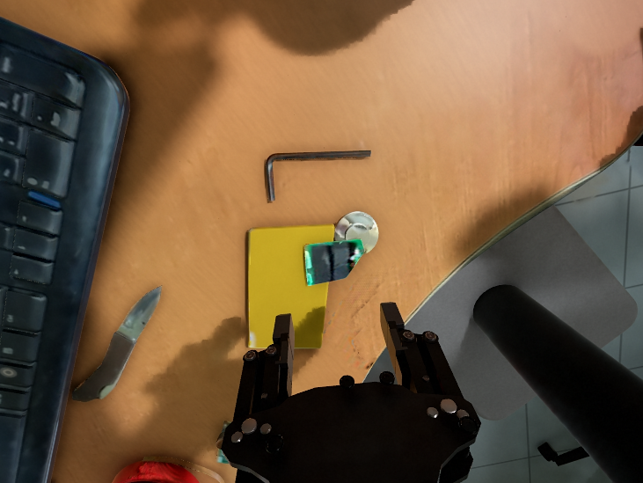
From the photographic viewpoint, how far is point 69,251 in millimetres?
216

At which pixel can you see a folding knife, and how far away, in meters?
(98,387), 0.264 meters

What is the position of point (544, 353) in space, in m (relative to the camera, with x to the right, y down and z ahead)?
(0.377, 0.189, 0.546)

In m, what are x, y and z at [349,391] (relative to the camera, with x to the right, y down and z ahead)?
(0.011, 0.059, 0.127)

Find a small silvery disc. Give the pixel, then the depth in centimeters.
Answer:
(354, 227), 22.3 centimeters

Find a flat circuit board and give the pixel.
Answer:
[347,252]

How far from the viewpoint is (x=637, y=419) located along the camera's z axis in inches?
15.85

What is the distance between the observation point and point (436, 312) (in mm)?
766

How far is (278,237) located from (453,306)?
0.653 meters

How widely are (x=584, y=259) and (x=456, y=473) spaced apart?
822 mm

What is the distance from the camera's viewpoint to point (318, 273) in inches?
9.10

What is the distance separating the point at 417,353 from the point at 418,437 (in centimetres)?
4.0

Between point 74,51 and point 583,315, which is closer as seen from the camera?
point 74,51

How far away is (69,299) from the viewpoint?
0.752 feet

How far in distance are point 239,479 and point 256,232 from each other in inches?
5.53

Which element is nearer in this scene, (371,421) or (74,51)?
(371,421)

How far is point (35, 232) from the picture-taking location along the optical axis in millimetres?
206

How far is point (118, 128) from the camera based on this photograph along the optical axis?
0.200 meters

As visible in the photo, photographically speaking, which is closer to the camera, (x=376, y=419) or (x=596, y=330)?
(x=376, y=419)

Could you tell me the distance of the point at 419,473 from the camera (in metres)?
0.099

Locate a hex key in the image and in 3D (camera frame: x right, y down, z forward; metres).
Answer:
(288,155), at (-0.022, -0.056, 0.212)
